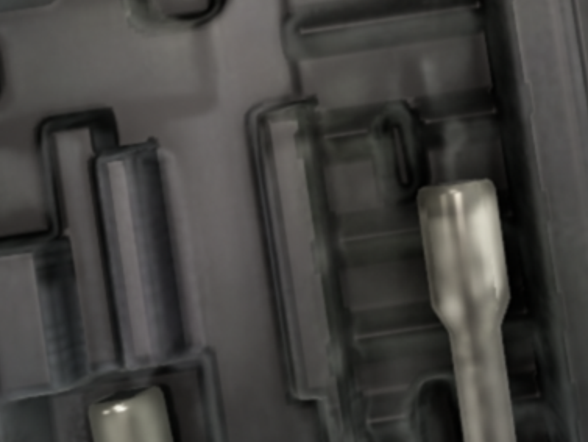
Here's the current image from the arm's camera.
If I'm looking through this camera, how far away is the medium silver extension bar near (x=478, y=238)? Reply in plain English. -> Depth: 13.8 centimetres.
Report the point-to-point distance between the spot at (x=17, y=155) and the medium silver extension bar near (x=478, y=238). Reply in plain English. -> Around 6.9 centimetres.
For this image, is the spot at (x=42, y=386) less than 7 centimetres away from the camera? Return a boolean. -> False
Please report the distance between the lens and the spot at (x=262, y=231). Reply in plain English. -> Around 15.3 centimetres.
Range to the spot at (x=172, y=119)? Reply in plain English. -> About 15.2 centimetres.
